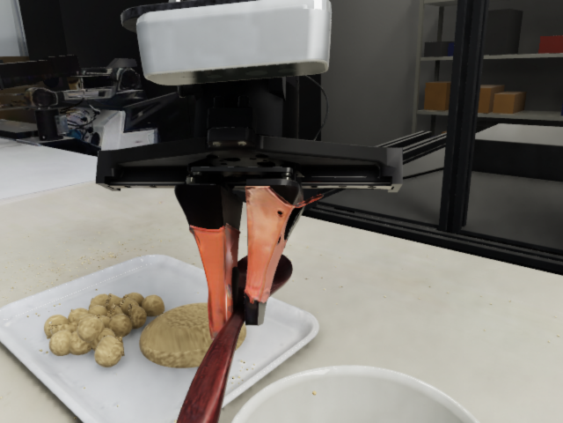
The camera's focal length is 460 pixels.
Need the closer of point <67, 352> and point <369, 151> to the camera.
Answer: point <369, 151>
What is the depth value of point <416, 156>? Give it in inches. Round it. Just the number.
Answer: 45
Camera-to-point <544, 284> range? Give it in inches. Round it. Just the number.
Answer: 19
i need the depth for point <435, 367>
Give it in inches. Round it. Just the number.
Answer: 14
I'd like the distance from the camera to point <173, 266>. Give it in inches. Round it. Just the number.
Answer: 20
